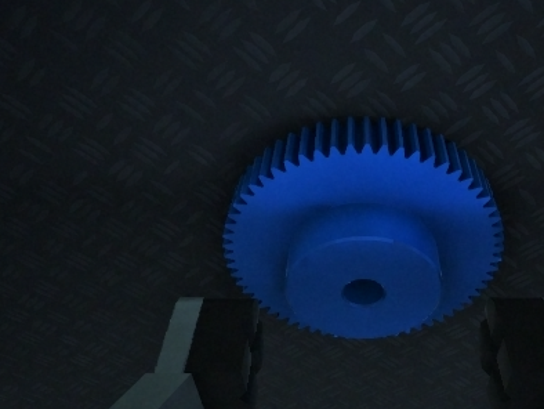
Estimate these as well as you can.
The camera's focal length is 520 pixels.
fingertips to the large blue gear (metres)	0.021
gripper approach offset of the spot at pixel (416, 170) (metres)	0.015
